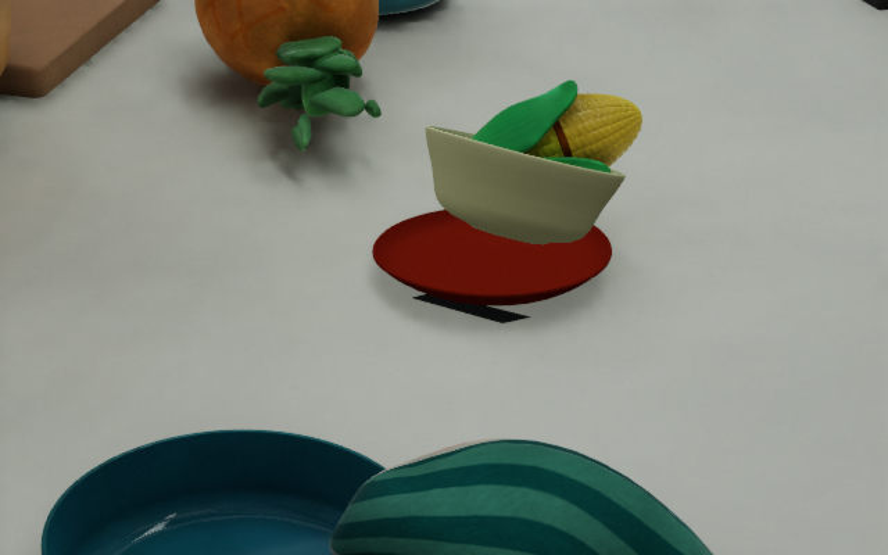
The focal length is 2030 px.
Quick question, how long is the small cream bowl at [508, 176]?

6.8 cm

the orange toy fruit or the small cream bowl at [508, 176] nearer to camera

The small cream bowl

